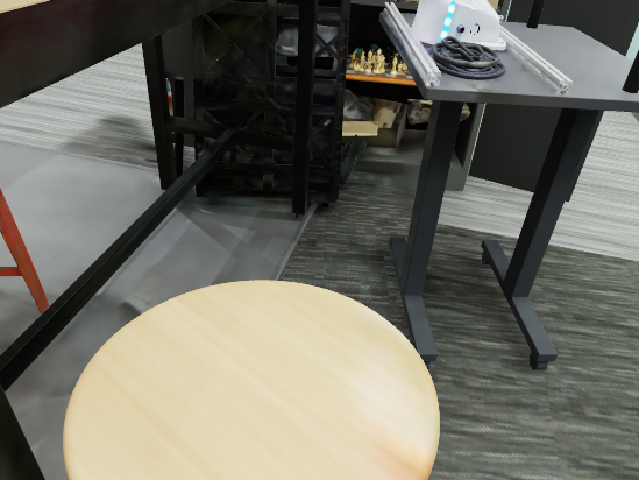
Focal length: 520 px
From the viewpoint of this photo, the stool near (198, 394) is 0.47 m away.
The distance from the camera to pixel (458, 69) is 1.00 m.
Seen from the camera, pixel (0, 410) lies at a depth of 0.54 m.
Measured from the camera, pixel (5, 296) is 1.55 m away.
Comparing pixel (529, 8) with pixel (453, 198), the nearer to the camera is pixel (529, 8).
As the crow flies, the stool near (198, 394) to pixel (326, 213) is 1.64 m.
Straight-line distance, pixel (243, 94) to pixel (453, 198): 1.00 m.
